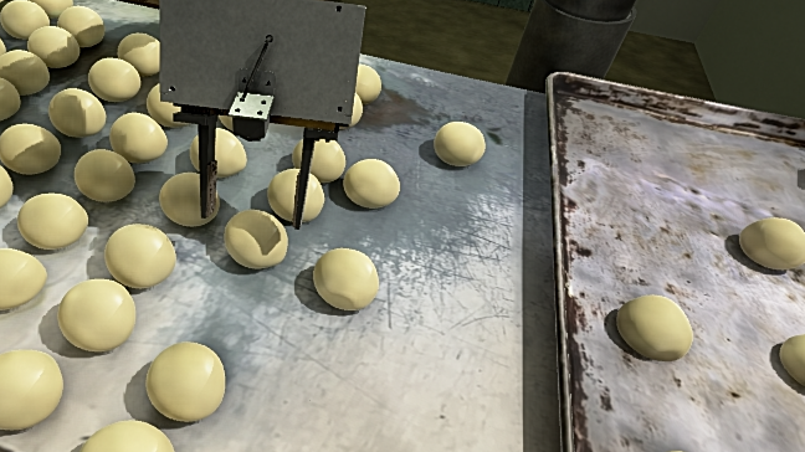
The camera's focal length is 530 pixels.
<question>What's the dough ball at <190, 394>'s width?
1) 11 centimeters
2) 6 centimeters
3) 3 centimeters</question>
<answer>2</answer>
<question>If I'm looking through this camera, how far away is the dough ball at <190, 394>?
1) 37 centimeters
2) 26 centimeters</question>
<answer>1</answer>
